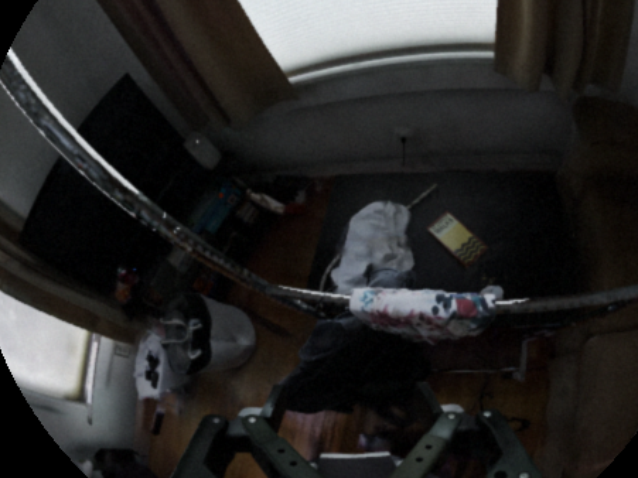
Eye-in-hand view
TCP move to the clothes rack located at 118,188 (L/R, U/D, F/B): 21.5 centimeters left, then 14.5 centimeters up, then 1.2 centimeters forward
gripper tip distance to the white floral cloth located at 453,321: 20.9 centimeters
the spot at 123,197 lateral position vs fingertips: 21.4 centimeters left
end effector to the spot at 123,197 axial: 2.0 centimeters
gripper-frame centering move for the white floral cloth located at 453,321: 14.3 centimeters right, then 1.3 centimeters down
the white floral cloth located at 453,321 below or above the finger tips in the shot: Above
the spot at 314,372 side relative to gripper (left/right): Left
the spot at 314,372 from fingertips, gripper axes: 6.1 centimeters left, then 17.4 centimeters down, then 30.3 centimeters forward
